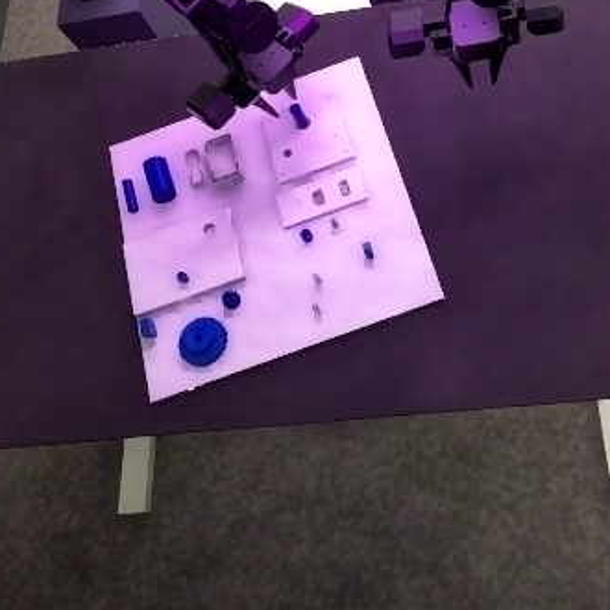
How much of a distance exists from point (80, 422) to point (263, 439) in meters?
0.854

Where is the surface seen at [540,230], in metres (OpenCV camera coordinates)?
(0.293, -0.093, 0.964)

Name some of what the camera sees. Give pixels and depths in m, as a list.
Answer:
- white task board (219,176): 1.099 m

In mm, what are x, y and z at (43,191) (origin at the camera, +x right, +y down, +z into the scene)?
(-373, -168, 1187)

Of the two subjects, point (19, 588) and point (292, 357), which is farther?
point (19, 588)

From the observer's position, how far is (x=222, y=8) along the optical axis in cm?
81.1

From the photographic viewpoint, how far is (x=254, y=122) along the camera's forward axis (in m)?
1.118

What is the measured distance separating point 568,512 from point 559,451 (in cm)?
11.9

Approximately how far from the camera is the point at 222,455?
6.225 ft

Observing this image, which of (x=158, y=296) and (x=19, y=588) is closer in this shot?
(x=158, y=296)

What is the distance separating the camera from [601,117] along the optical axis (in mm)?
983

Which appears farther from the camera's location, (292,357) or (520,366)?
(292,357)

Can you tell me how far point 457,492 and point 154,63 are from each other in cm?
107.4

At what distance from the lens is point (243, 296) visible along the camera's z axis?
1044mm

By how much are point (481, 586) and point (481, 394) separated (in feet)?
2.878

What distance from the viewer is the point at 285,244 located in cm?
104.9

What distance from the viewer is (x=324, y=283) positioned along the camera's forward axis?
101.8cm

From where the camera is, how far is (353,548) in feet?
5.773
